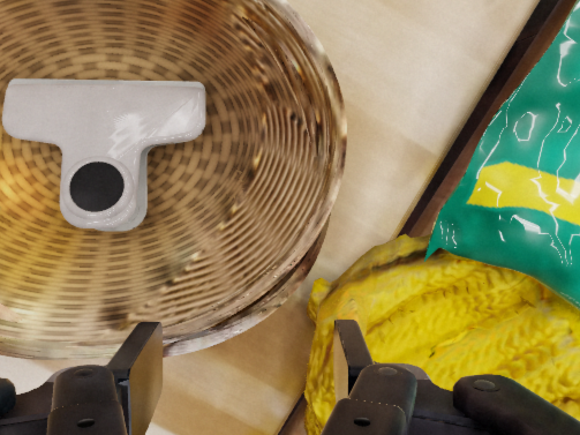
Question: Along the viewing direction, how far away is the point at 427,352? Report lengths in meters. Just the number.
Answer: 0.290

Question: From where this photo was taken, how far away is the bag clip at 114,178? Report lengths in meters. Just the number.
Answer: 0.231

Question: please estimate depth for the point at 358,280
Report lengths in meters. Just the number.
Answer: 0.291

